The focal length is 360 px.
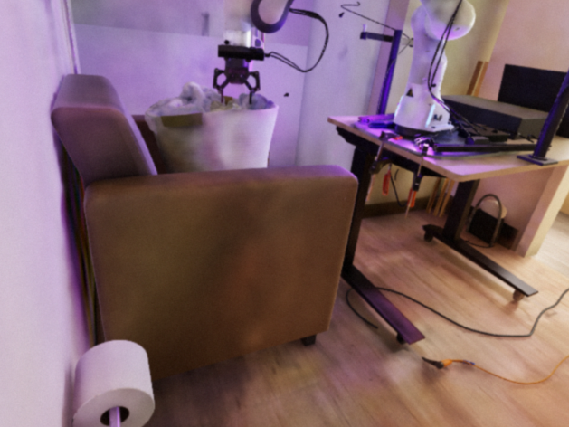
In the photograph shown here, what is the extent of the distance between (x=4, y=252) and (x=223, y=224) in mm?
584

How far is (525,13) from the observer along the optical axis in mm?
1979

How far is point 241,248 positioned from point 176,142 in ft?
1.282

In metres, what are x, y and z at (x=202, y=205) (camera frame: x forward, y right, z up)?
(0.868, -0.198, 0.018)

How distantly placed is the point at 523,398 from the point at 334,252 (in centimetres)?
85.7

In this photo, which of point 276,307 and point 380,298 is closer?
point 276,307

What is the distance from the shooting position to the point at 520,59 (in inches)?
79.78

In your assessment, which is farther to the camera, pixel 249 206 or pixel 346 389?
pixel 346 389

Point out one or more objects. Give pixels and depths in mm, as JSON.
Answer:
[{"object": "brown armchair", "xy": [242, 245], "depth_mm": 970}]

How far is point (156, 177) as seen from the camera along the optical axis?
2.835ft

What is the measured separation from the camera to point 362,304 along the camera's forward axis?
5.260 feet

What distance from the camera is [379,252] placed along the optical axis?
2.008 m

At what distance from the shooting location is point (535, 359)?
1417 millimetres

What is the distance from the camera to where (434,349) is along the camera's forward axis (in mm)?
1409

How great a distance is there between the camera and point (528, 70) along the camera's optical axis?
62.08 inches

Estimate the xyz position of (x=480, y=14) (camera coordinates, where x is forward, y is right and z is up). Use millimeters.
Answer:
(2035, 1106, 1124)

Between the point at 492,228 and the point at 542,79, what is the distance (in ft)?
3.090

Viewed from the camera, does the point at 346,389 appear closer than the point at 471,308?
Yes
